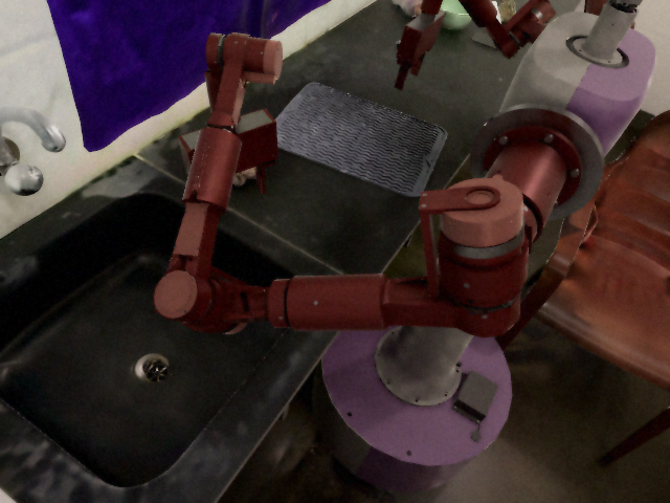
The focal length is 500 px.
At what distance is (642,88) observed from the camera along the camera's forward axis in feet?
2.169

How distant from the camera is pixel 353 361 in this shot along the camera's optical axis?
1418mm

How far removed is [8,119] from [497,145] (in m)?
0.657

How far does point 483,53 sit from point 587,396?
1.263m

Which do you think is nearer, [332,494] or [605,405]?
[332,494]

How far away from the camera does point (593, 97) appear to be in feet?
2.070

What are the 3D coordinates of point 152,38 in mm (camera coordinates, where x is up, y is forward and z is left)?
(409, 959, 351)

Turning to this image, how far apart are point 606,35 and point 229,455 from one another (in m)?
0.783

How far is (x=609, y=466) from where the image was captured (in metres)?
1.656

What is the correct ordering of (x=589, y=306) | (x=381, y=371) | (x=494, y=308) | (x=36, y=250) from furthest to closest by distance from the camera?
1. (x=589, y=306)
2. (x=381, y=371)
3. (x=36, y=250)
4. (x=494, y=308)

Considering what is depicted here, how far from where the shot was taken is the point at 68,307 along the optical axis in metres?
1.018

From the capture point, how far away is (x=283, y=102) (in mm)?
1291

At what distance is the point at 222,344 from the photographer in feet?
3.405

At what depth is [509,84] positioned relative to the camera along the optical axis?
5.002 feet

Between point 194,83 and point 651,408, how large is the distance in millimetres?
1888

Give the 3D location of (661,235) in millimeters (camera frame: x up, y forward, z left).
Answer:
(55, 1682, -1099)

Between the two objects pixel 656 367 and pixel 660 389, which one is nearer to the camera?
pixel 656 367
